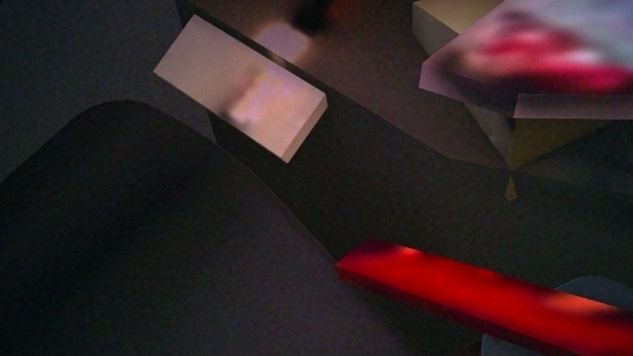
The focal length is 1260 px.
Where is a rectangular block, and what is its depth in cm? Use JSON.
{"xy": [260, 101], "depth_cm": 89.2}
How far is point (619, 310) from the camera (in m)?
0.66
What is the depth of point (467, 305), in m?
0.68
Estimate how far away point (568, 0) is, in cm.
76.8
